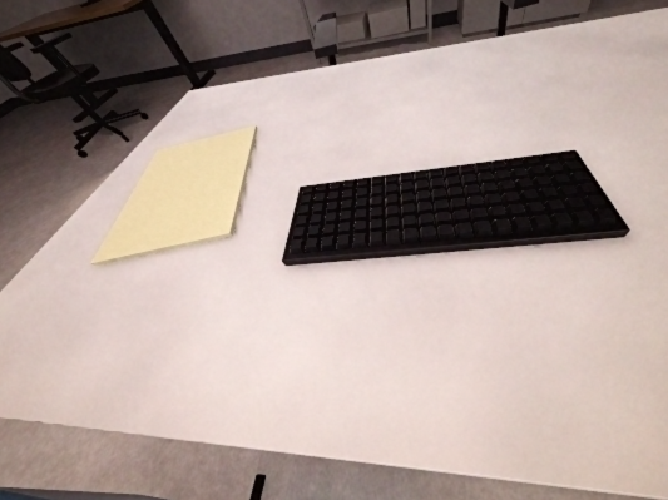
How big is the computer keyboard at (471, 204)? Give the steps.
Real size ≈ 34.9 cm
Edges: (292, 220), (605, 193)
Size in the image = √((605 − 292)² + (220 − 193)²) = 314 px
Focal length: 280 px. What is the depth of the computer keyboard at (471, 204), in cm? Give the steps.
Distance from the camera = focal length × real size / size in the image = 280 × 34.9 / 314 = 31.1 cm
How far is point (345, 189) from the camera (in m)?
0.376
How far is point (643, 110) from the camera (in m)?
0.383
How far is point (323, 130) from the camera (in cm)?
50.7
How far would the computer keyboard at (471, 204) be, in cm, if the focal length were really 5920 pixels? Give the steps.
Distance from the camera = focal length × real size / size in the image = 5920 × 34.9 / 314 = 658.0 cm
